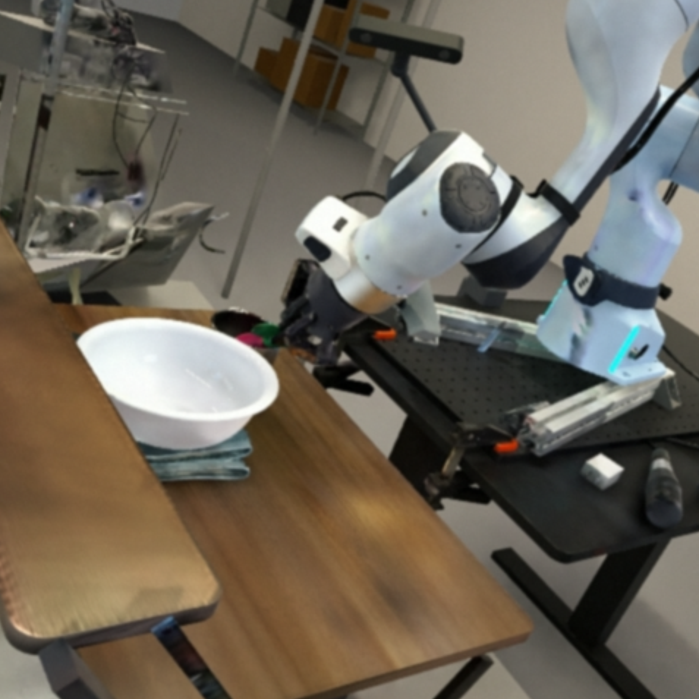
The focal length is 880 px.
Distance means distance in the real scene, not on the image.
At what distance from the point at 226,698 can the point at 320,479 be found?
1.194 feet

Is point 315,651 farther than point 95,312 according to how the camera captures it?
No

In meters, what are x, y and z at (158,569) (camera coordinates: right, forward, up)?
(-0.126, 0.579, -0.145)

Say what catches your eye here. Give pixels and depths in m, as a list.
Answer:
- white charger [592,471]: 1.118 m
- black tapered cylinder [660,487]: 1.085 m

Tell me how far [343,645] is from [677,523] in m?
0.54

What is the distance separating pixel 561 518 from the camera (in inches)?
40.16

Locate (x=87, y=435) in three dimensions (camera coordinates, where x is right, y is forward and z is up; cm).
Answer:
(-20.3, 67.9, -6.7)

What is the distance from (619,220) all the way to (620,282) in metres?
0.09

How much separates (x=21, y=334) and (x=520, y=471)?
2.008 feet

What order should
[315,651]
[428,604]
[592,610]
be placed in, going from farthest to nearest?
[592,610] > [428,604] > [315,651]

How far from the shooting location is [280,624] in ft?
2.48

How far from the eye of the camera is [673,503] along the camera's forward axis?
1.05 metres

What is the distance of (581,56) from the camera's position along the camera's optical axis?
2.819 ft

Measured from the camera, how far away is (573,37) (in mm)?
860

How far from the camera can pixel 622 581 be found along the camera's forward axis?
1905 mm

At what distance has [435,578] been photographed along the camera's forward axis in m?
0.89

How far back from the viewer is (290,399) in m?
1.11

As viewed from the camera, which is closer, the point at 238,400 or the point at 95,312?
the point at 238,400
